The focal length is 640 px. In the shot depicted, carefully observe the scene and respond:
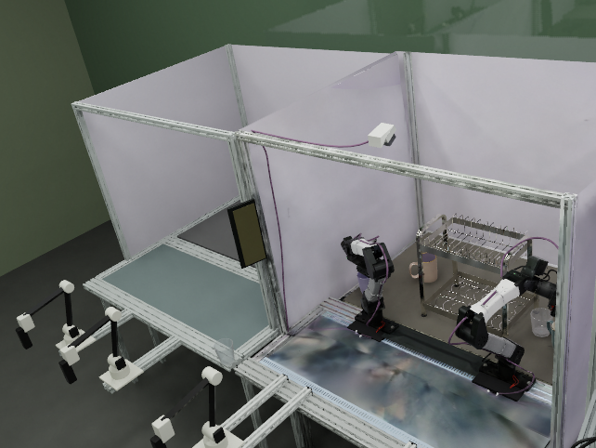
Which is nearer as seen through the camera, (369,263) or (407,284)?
(369,263)

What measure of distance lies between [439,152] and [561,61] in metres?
0.755

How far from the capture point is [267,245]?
2628mm

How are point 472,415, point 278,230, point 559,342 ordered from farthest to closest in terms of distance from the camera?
point 278,230
point 472,415
point 559,342

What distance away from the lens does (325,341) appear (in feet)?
8.945

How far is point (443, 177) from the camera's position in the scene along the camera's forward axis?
181.5 centimetres

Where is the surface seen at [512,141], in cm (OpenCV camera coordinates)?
(94.4, -36.1, 282.7)

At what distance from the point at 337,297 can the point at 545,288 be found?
1087 millimetres

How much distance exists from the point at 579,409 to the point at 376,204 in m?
1.400

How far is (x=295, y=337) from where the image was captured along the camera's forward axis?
2.781 metres

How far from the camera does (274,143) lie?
2.270 meters

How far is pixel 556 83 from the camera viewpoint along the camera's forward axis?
2573 millimetres

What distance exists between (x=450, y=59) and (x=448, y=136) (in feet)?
1.217

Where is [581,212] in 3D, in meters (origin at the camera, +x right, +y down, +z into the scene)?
(0.721, -0.029, 1.632)

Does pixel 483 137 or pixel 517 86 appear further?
pixel 483 137

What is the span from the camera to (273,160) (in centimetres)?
258.1

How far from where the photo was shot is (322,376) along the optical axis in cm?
253.5
